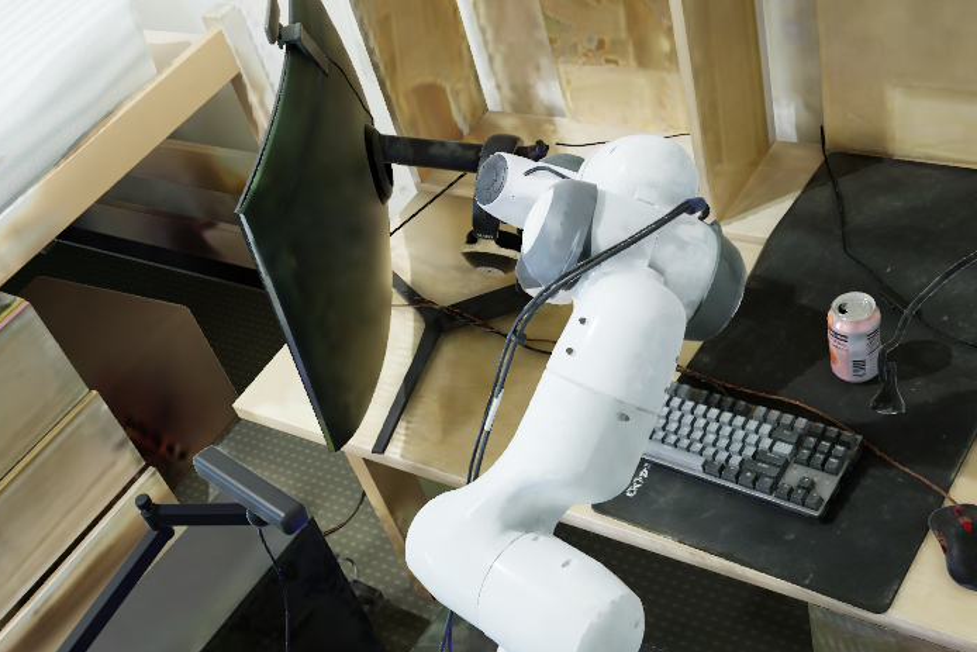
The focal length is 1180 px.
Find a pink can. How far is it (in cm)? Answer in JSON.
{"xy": [856, 311], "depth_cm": 154.2}
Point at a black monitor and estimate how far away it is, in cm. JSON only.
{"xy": [321, 137], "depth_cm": 152.5}
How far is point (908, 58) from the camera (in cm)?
175.7
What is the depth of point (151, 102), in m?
2.488
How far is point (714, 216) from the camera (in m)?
1.874
